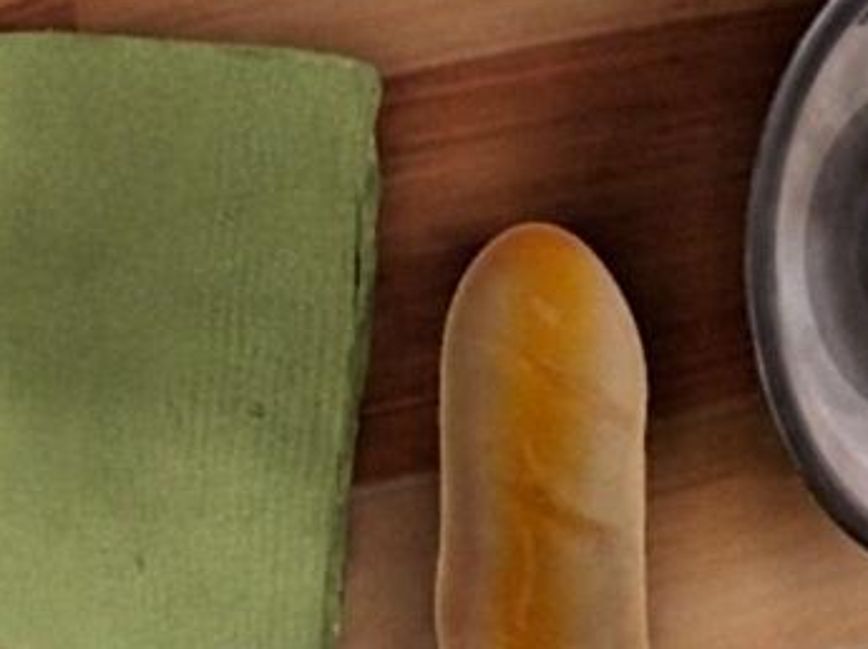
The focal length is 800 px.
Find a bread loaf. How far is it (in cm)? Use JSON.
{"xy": [567, 594], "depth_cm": 9.4}
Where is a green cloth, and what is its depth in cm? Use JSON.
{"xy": [54, 363], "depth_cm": 10.7}
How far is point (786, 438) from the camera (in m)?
0.093
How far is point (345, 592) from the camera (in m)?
0.119
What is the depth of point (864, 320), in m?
0.125
